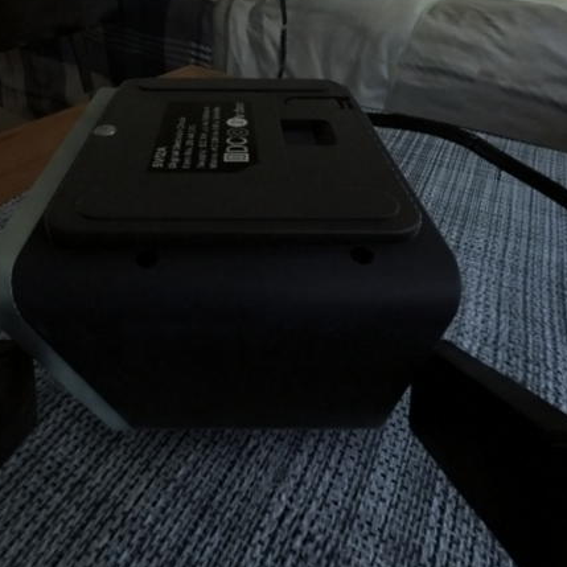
**What's the distance to the small black box seen at (x=146, y=205) from the camera position, in mm? Just the number.**
66

**What's the distance to the black power cable seen at (x=472, y=139) from the camera position, in mm? Just the number.**
110

**What's the distance to point (x=61, y=353) from the camera position, in mm? Just the number.**
69

**What's the distance to point (x=172, y=491) from the camera position, in mm? Just the number.**
99

